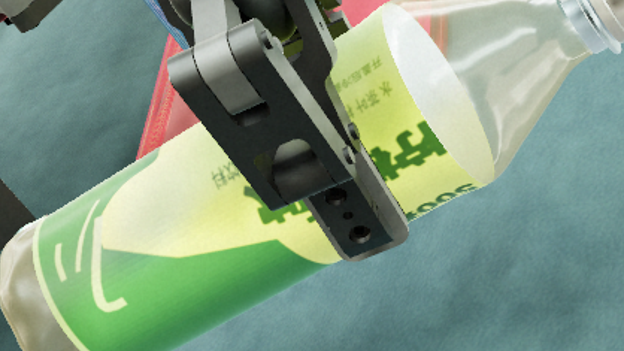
Prompt: What's the spatial distance between the spot at pixel (212, 64) and the spot at pixel (487, 311)?
a) 12.5 cm
b) 17.8 cm
Response: b

Prompt: How far off is the spot at pixel (97, 305) from the spot at pixel (72, 44)?
a) 24.1 cm
b) 41.2 cm
Response: b

Prompt: Report the depth value at the spot at pixel (72, 44).
a) 34.6 cm
b) 21.7 cm
c) 87.7 cm
d) 55.0 cm
Response: c

Prompt: Could you figure out which of the spot at pixel (405, 185) and the spot at pixel (212, 64) is farther away?
a) the spot at pixel (405, 185)
b) the spot at pixel (212, 64)
Response: a

